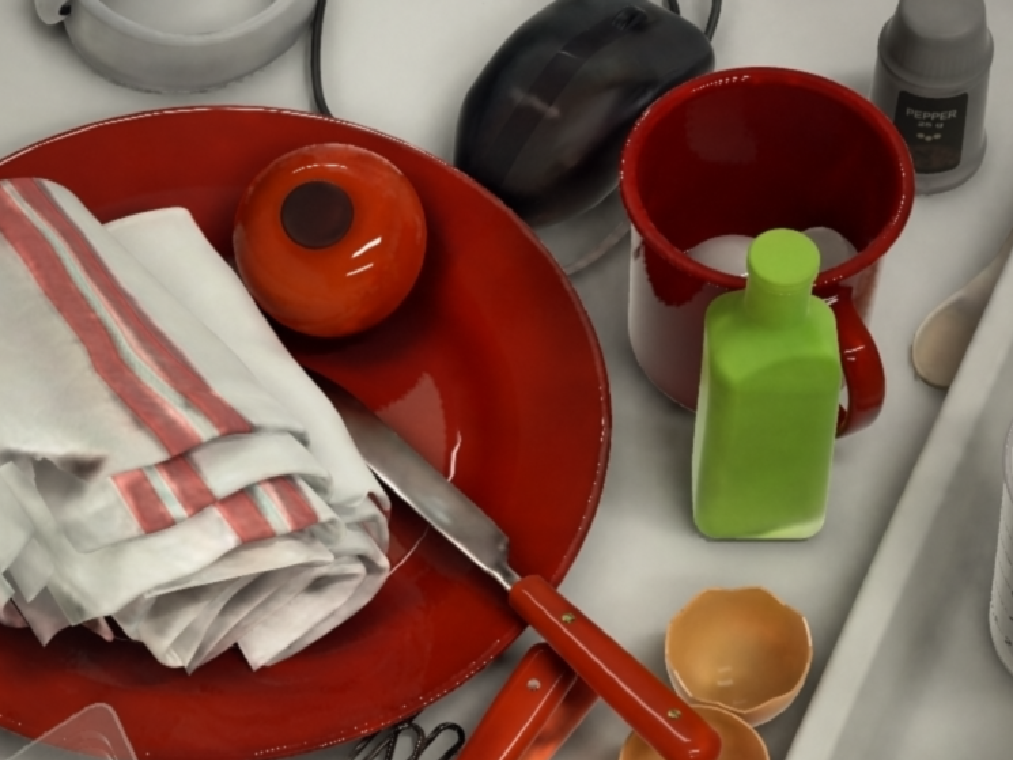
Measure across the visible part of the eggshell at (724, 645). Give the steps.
Real size ≈ 4.5 cm
Edge pixels: (667, 626), (807, 673)
Size in pixels = √((807 − 667)² + (673 − 626)²) = 148 px
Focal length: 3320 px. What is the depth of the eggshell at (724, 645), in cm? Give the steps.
Depth = focal length × real size / size in pixels = 3320 × 4.5 / 148 = 100.9 cm
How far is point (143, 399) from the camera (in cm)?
99.0
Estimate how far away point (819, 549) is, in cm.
106.0
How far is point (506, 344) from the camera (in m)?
1.087
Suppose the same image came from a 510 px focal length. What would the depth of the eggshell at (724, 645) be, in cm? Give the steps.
Depth = focal length × real size / size in pixels = 510 × 4.5 / 148 = 15.5 cm
